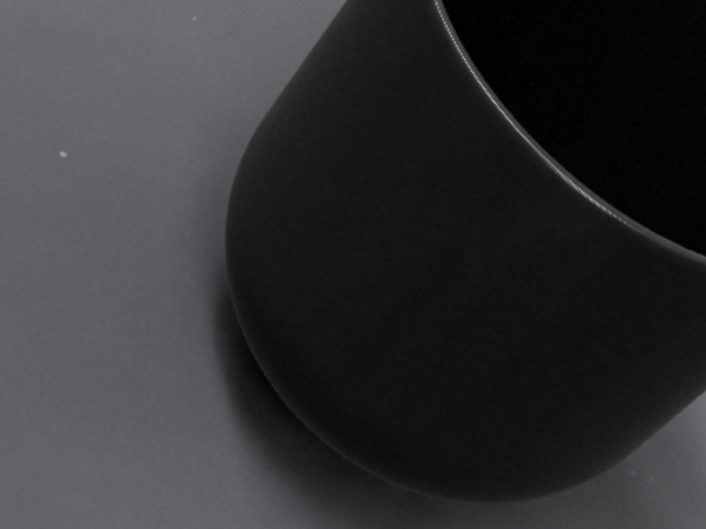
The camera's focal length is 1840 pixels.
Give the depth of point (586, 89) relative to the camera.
Approximately 204 mm.
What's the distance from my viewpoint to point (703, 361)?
Approximately 165 mm.
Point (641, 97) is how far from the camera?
Approximately 201 mm.
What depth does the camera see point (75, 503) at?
Approximately 173 mm.
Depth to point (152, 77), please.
Approximately 213 mm.
